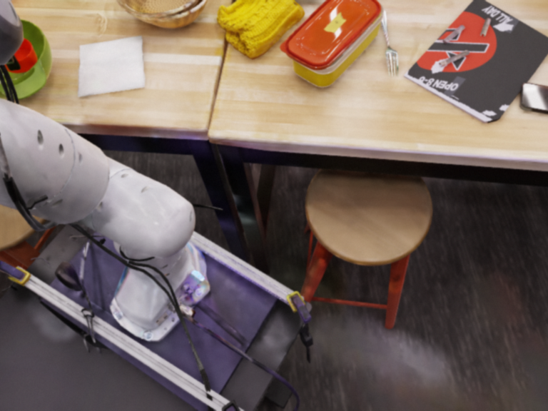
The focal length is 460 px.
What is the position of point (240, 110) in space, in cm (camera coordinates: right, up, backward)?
(-7.1, 20.4, -98.9)

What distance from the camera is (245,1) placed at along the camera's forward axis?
1.107 meters

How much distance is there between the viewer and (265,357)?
3.109 feet

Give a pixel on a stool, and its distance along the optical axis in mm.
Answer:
[391,224], 1196 mm

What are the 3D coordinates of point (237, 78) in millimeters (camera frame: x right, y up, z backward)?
(-82, 286, -1030)

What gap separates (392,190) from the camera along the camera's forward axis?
123.7 centimetres

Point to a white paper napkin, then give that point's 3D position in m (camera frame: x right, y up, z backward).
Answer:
(119, 68), at (-0.352, 0.313, -1.056)

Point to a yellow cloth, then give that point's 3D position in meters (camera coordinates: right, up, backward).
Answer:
[255, 21], at (-0.040, 0.414, -1.032)

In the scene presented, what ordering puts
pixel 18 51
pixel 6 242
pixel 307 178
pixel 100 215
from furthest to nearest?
pixel 307 178
pixel 6 242
pixel 18 51
pixel 100 215

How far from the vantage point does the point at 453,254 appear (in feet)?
6.003

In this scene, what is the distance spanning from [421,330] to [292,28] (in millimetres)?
1203

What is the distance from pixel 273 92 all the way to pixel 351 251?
1.471 ft

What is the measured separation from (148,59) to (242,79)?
0.228 meters

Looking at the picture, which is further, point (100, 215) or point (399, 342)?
point (399, 342)

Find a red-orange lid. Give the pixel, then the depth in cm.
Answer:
(357, 16), 97.5 cm

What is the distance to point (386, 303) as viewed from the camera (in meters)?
1.759

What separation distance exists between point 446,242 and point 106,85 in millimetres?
1418

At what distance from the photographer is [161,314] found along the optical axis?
0.930m

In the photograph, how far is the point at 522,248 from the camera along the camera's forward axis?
5.983ft

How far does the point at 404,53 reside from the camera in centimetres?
103.2

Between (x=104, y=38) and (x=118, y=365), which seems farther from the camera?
(x=104, y=38)
